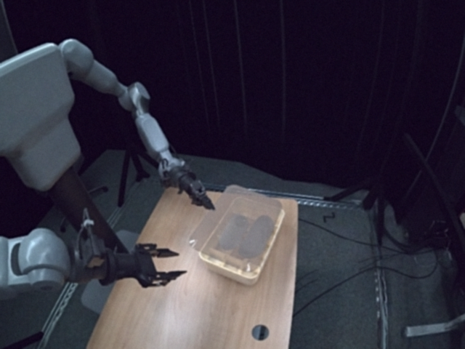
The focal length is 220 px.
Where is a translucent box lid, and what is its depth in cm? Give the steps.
Location: (224, 233)
Endpoints: (207, 212), (269, 239)
Apparent size = sqrt((269 - 207)^2 + (239 - 212)^2) = 68 px
Real size: about 19.6 cm
Depth = focal length * real size / apparent size = 220 * 19.6 / 68 = 63.4 cm
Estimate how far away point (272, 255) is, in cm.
72.2
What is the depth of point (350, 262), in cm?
127.4
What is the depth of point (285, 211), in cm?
86.5
